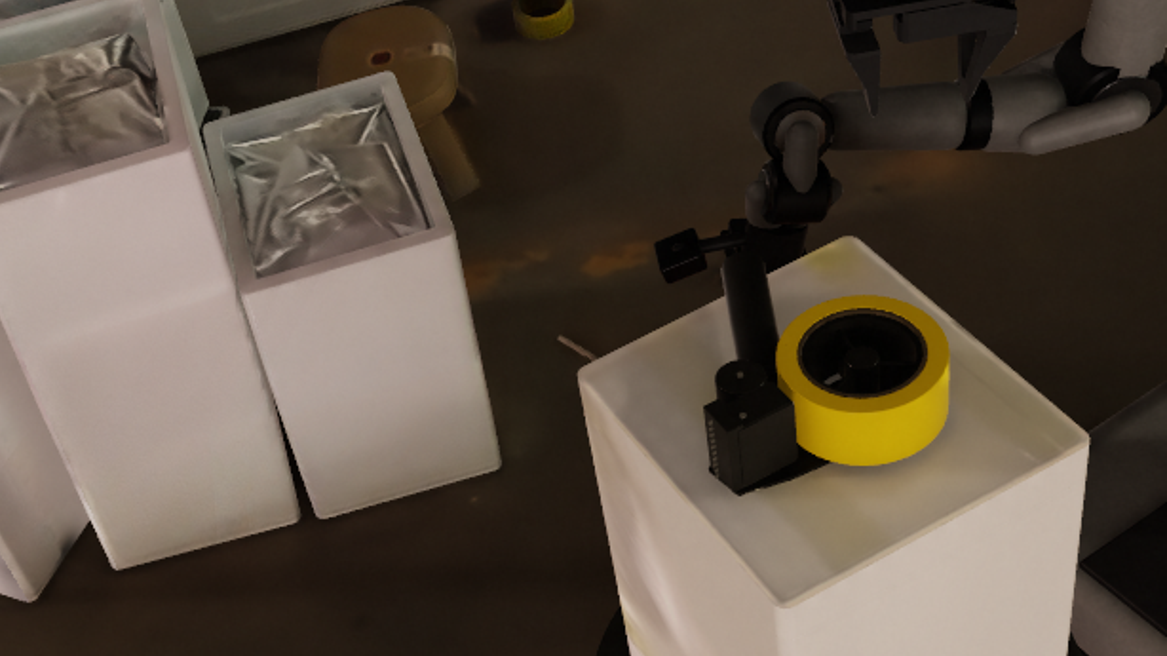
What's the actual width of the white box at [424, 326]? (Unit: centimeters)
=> 26cm
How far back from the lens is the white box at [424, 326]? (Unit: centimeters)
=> 208cm
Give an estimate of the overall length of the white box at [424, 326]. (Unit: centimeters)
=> 40cm
